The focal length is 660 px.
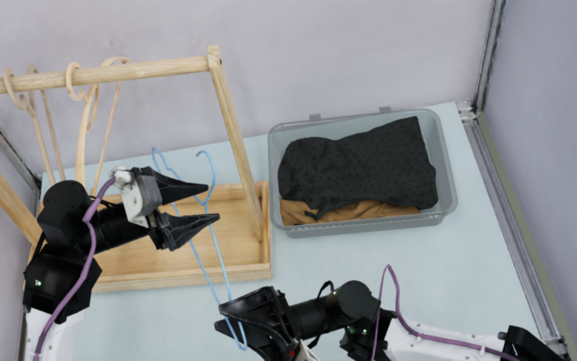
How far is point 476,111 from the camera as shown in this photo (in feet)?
5.695

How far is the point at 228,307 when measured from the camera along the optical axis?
3.282 feet

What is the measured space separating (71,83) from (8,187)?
40.5cm

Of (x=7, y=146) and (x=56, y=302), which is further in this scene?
(x=7, y=146)

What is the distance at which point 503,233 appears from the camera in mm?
1534

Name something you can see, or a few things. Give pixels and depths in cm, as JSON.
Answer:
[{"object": "thin wooden hanger", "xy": [22, 102], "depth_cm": 117.1}, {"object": "wooden clothes rack", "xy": [240, 201], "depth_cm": 163.5}, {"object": "wide wooden hanger", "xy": [80, 169], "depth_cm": 115.6}, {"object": "blue wire hanger", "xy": [213, 169], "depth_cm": 94.4}, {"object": "dark dotted garment", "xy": [344, 170], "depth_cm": 156.2}]

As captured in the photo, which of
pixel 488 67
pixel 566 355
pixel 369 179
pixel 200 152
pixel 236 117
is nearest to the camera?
pixel 200 152

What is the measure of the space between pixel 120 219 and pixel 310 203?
2.222 feet

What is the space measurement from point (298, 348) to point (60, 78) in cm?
60.8

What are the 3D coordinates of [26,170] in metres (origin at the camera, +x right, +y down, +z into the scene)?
(-0.674, -0.027, 1.706)

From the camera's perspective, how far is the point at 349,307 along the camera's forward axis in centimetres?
97.7

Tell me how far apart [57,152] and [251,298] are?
21.35 inches

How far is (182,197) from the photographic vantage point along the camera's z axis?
3.286 ft

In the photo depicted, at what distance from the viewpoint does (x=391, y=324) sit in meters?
1.037

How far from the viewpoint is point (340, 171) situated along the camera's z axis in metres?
1.557

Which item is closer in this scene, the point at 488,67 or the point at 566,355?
the point at 566,355

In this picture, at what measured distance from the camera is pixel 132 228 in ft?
2.998

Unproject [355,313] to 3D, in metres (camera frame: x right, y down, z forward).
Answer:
(0.098, 0.196, 0.976)
